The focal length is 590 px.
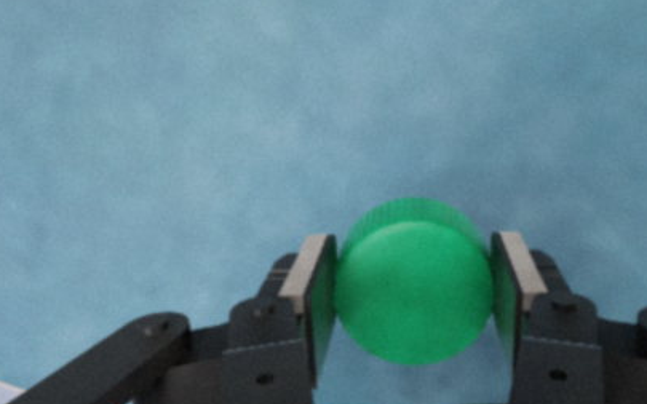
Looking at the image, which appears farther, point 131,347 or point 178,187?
point 178,187

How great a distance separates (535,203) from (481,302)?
0.360ft

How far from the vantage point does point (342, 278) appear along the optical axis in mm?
147

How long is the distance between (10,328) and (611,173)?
10.89 inches

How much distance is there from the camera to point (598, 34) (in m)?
0.212

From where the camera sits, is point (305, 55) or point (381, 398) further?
point (381, 398)

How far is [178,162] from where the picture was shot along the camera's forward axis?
25.7 cm

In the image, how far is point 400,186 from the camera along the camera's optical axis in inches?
9.65

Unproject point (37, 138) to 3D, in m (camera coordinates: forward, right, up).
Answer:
(0.263, -0.115, 0.027)

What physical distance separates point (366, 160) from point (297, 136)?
3.0 cm

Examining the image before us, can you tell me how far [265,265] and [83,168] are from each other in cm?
8.5

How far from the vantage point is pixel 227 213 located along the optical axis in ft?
0.857

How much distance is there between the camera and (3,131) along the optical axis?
0.264 m

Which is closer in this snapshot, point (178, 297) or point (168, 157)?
point (168, 157)

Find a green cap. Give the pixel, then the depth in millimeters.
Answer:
[385, 272], 144 millimeters

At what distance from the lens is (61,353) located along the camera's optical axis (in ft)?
0.976

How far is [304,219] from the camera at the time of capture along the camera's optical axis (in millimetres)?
257

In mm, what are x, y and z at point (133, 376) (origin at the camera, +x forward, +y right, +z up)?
(100, -29, -27)
